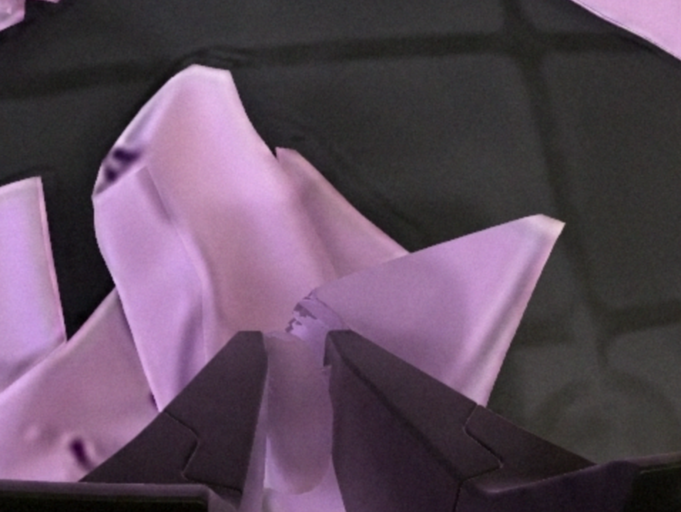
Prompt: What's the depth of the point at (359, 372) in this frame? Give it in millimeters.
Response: 88 mm

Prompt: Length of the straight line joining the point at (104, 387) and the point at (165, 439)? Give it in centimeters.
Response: 10.0 cm

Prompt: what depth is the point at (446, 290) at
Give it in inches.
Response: 4.2 in

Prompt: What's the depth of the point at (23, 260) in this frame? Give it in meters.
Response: 0.160 m

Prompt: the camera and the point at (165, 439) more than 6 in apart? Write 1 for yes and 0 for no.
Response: 0

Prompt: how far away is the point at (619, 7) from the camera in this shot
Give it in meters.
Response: 0.205 m

